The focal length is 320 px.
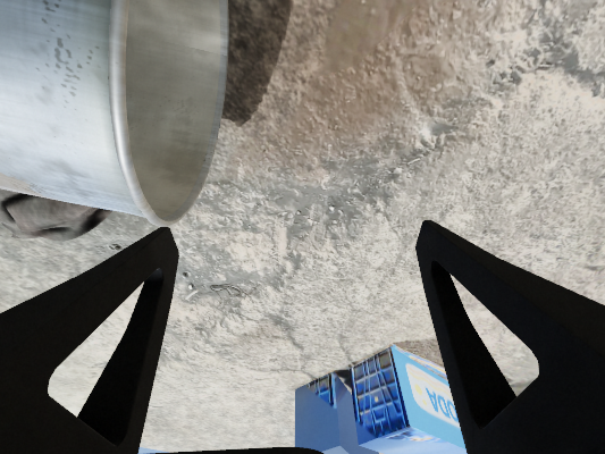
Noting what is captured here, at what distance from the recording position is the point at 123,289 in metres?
0.09

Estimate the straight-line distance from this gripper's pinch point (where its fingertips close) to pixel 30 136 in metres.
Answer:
0.18

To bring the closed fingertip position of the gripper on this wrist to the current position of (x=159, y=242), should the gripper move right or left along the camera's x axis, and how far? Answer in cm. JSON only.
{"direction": "left", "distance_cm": 4.4}

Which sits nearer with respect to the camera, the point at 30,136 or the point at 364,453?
the point at 30,136

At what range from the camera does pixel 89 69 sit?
0.556ft

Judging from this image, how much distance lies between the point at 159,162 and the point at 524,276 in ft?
1.27

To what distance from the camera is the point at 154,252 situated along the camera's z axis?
10.1cm

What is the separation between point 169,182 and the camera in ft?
1.20

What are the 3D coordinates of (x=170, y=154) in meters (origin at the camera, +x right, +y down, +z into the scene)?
(-0.157, -0.086, 0.387)

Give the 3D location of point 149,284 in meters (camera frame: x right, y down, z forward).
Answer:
(-0.050, 0.019, 0.106)

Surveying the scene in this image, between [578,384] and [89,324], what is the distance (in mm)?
96

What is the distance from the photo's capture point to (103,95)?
174mm

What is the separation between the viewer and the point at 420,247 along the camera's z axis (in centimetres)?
11.6

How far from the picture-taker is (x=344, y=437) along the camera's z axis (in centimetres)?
80.6

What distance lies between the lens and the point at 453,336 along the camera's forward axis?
0.319ft

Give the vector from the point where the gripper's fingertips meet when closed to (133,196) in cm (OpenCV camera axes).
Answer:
(-11.0, -2.3, 9.7)

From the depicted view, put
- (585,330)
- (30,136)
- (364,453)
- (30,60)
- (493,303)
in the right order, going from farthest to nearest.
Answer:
(364,453)
(30,136)
(30,60)
(493,303)
(585,330)

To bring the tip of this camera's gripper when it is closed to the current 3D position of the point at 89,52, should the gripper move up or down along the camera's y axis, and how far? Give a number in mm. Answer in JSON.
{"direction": "up", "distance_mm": 92}

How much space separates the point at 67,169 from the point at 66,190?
3.0cm

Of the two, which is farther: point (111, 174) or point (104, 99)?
point (111, 174)

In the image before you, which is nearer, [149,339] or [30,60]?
[149,339]

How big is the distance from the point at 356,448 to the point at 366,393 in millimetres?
212

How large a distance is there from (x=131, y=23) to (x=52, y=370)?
0.41 m

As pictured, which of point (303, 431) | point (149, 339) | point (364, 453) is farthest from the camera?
point (364, 453)

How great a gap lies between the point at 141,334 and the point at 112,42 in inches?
5.73

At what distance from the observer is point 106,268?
82 mm

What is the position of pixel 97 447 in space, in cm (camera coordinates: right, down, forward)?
(-4.7, 5.1, 7.5)
